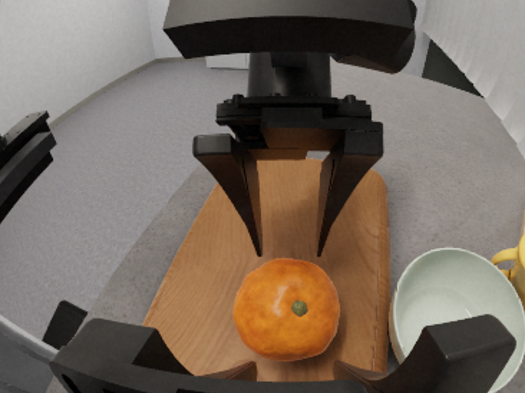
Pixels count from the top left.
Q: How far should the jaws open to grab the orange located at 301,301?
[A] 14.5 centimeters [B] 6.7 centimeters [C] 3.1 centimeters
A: [B] 6.7 centimeters
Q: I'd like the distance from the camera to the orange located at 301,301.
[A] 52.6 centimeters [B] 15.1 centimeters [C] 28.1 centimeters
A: [B] 15.1 centimeters
